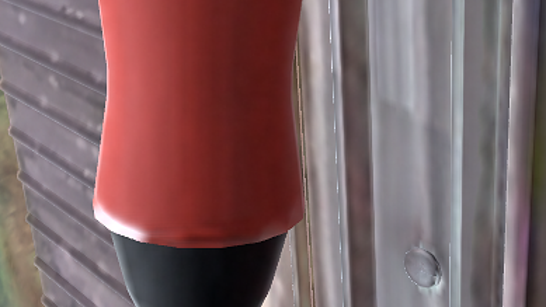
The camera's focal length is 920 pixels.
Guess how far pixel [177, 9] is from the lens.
approx. 3.2 in
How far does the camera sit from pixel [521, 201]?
approx. 5.4 in
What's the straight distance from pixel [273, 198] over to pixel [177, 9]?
approx. 0.8 in
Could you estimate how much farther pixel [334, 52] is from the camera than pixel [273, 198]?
approx. 3.5 in
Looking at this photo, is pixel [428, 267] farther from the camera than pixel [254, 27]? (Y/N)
Y
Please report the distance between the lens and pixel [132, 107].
approx. 3.5 in
